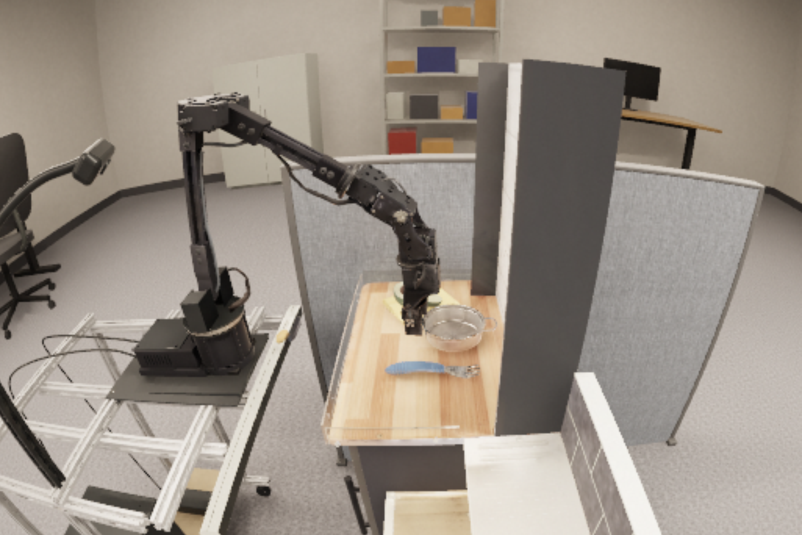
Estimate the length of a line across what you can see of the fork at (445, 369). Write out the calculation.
Physical size ~ 13.0 cm
Edge pixels: (387, 367), (479, 371)
Apparent size = sqrt((479 - 387)**2 + (371 - 367)**2) = 92 px
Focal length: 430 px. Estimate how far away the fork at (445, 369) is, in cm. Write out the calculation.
Distance = focal length * physical size / apparent size = 430 * 13.0 / 92 = 60.8 cm
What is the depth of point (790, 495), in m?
1.025
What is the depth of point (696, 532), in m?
0.971
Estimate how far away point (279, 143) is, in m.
0.443
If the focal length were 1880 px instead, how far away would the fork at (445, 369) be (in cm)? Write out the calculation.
Distance = focal length * physical size / apparent size = 1880 * 13.0 / 92 = 265.7 cm
